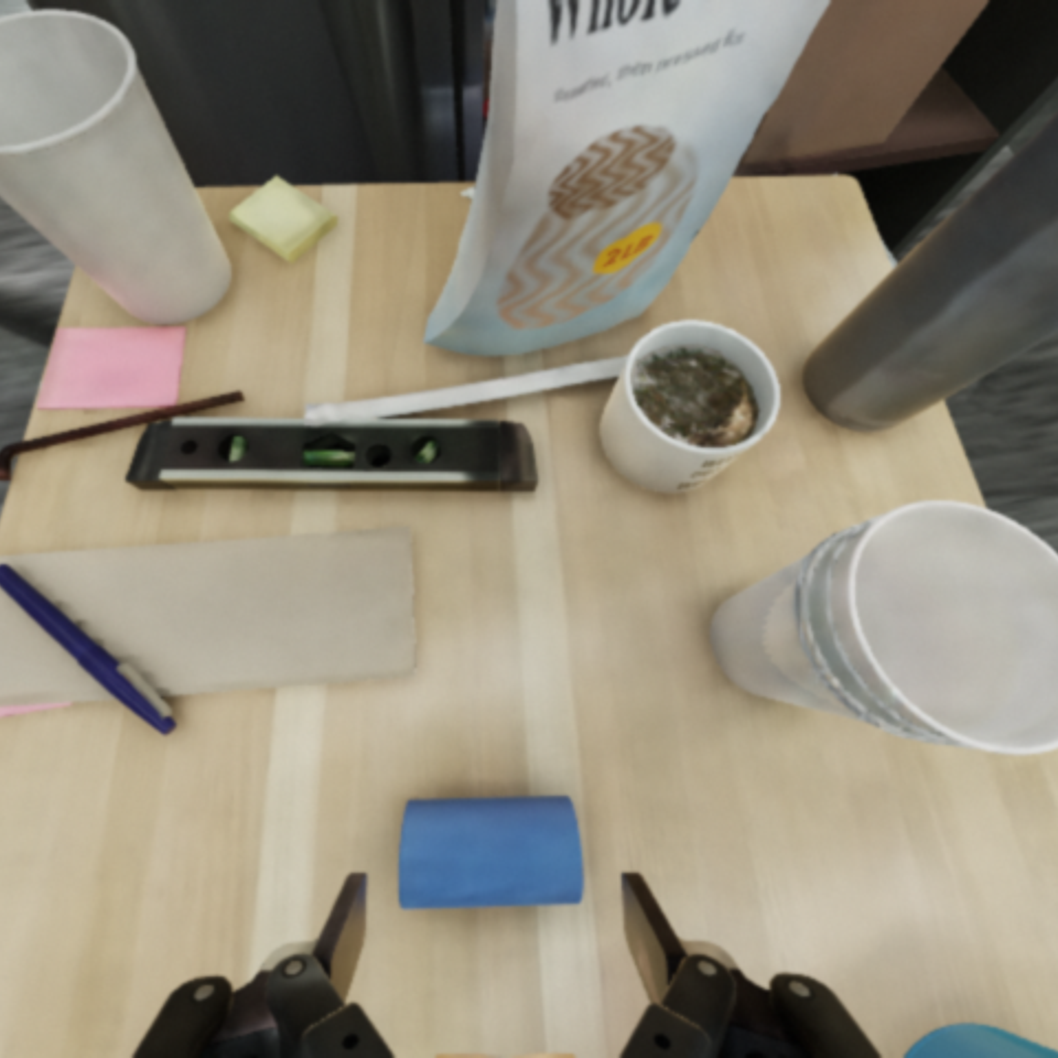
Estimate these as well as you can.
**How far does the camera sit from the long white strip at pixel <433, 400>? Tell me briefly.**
Looks like 285 mm.

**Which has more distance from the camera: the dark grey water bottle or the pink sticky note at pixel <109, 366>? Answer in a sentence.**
The pink sticky note is further.

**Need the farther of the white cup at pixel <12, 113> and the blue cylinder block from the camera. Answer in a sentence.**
The white cup is farther.

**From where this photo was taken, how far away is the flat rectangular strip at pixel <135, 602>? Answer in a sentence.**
The flat rectangular strip at pixel <135, 602> sits about 258 mm away.

